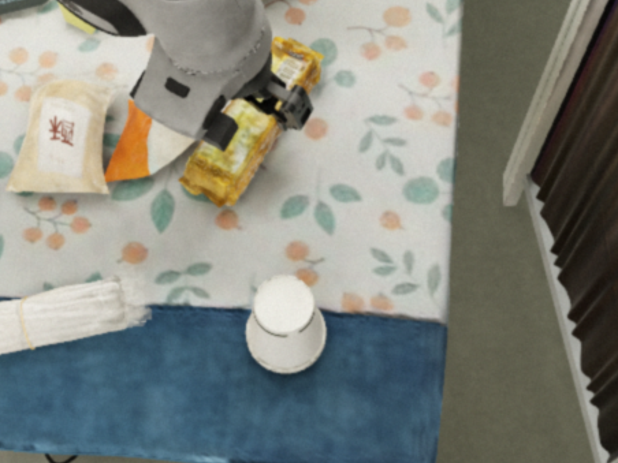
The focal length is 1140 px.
The straight-line distance between the surface at x=338, y=60 and the surface at x=22, y=82 is 32.9 centimeters.
Seen from the camera, the food bag at x=69, y=111 lies at a depth of 112.1 centimeters.
Measured from the camera, the white cup at x=278, y=335 is 99.4 centimeters away.
The depth at the surface at x=213, y=213 is 113.5 centimeters.
The depth of the surface at x=338, y=60 is 119.8 centimeters.
Along the camera's viewing axis, the surface at x=434, y=421 is 105.5 centimeters out.
From where the picture was taken, the surface at x=346, y=146 is about 116.1 centimeters away.
The depth at the surface at x=22, y=82 is 119.0 centimeters.
